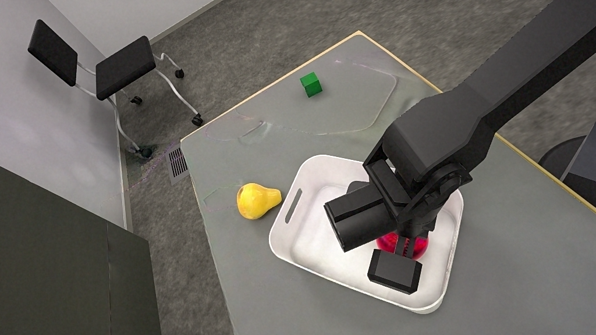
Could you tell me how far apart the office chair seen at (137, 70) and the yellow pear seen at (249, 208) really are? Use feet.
5.7

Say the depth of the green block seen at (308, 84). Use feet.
2.6

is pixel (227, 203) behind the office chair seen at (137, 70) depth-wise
No

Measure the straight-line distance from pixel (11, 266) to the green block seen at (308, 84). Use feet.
3.6

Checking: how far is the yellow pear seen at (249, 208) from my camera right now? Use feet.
2.1

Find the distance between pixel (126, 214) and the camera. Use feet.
6.2

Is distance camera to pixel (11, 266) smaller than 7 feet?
Yes

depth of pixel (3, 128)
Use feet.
4.7

